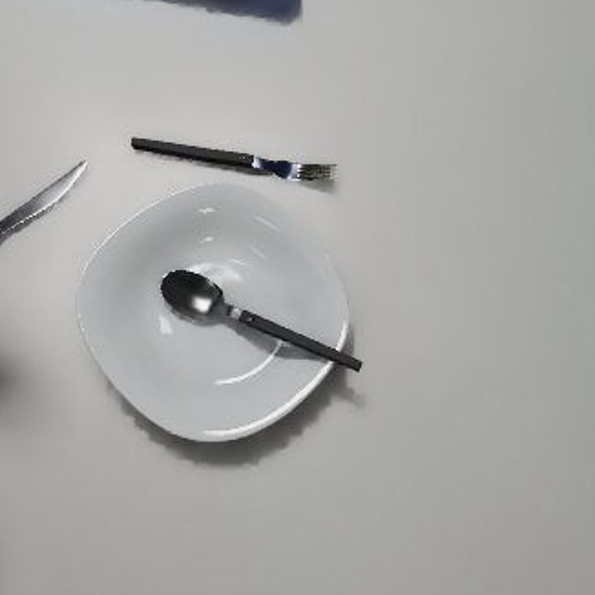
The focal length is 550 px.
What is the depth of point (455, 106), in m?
0.59
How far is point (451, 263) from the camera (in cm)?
55.2
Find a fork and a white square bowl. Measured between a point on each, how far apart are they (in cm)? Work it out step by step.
Fork: pixel (223, 156), depth ≈ 52.4 cm
White square bowl: pixel (243, 365), depth ≈ 49.5 cm
Offset in the image plane ≈ 20.0 cm
Depth offset = 52.4 − 49.5 = 2.9 cm
Total distance = √(offset in the image plane² + depth offset²) = √(20.0² + 2.9²) = 20.2 cm
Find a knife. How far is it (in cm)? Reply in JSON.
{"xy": [24, 210], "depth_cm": 49.2}
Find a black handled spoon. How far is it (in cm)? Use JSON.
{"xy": [188, 300], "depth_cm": 49.6}
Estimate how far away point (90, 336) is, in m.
0.45
